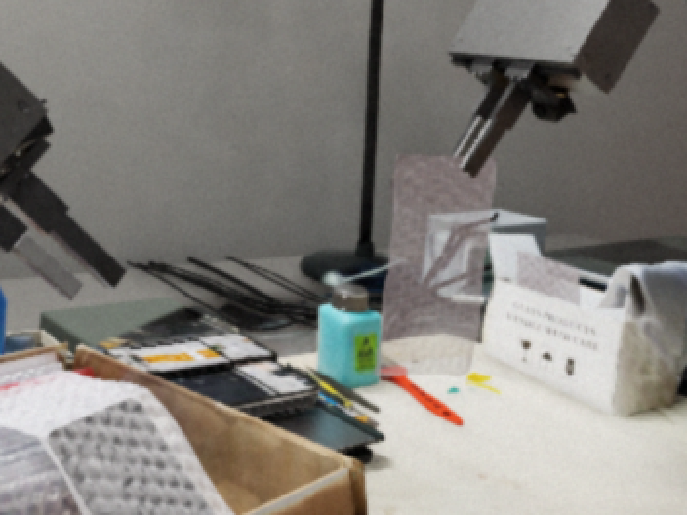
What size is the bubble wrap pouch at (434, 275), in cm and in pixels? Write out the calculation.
Actual size ≈ 17.1 cm
Opposite edges: (427, 374), (444, 154)
Size in pixels = √((444 − 427)² + (374 − 154)²) = 221 px
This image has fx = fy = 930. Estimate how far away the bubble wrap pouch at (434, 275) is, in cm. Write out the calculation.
Depth = focal length × actual size ÷ size in pixels = 930 × 17.1 ÷ 221 = 72.0 cm
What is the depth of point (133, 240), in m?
1.34
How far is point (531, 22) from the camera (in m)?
0.70
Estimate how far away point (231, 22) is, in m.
1.38
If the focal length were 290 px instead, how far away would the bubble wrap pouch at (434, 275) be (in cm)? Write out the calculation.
Depth = focal length × actual size ÷ size in pixels = 290 × 17.1 ÷ 221 = 22.4 cm
